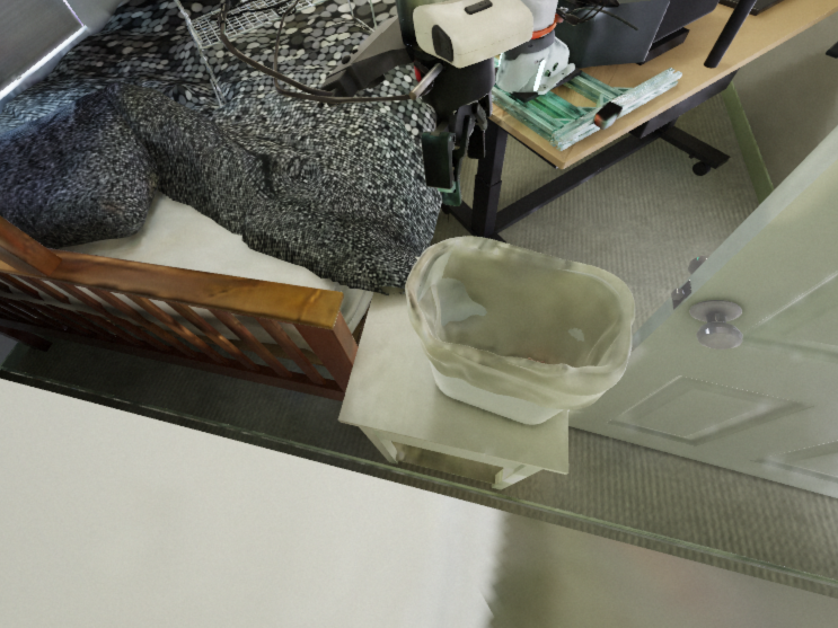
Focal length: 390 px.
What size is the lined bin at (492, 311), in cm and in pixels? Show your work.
True size ~ 25.9 cm
Opposite edges: (407, 305), (628, 362)
Apparent size = sqrt((628 - 407)**2 + (362 - 305)**2) = 228 px
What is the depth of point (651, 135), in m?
1.787
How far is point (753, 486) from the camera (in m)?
1.139
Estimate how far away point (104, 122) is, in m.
1.038
